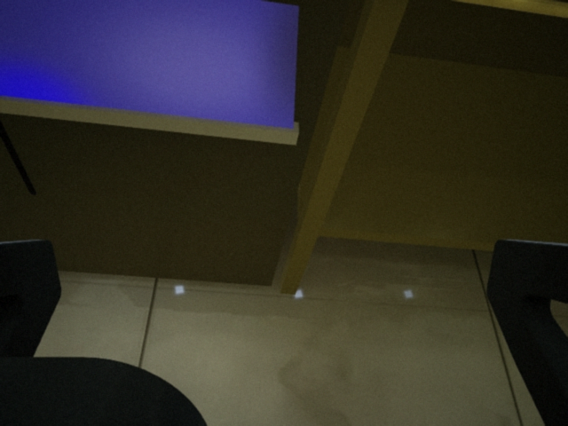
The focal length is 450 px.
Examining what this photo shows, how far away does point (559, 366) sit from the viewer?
0.081 m

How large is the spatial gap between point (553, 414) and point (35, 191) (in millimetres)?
768

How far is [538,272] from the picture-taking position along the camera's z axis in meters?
0.084

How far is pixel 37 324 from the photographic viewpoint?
0.311ft

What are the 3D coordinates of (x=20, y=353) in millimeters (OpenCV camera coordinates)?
(-52, 28, 89)

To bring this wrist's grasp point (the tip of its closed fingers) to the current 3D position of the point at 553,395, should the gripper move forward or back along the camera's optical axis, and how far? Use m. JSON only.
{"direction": "back", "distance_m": 0.023}

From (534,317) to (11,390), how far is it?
9.3 cm

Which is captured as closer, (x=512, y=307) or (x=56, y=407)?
(x=56, y=407)

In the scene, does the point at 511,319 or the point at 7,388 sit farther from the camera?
the point at 511,319

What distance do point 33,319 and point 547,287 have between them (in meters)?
0.101

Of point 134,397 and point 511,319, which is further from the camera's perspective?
point 511,319

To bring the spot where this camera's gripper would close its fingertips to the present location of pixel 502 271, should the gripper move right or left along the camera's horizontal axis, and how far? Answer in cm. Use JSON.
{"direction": "right", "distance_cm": 5.0}

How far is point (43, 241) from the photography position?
97 mm

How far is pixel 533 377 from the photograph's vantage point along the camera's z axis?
86mm

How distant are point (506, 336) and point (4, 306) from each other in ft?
0.340

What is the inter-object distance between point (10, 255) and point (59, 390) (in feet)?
0.256

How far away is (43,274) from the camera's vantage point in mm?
97

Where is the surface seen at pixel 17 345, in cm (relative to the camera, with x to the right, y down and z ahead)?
(-5.2, 2.6, 8.8)

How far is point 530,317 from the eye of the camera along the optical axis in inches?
3.50

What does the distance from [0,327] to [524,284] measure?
0.103 metres

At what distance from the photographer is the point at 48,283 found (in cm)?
9.9

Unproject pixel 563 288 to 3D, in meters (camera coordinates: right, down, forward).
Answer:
(0.048, 0.013, 0.077)

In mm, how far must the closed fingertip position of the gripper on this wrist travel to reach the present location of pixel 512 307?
51

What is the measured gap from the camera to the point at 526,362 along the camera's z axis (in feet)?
0.289

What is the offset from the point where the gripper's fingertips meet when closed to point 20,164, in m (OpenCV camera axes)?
(-0.382, -0.083, 0.552)
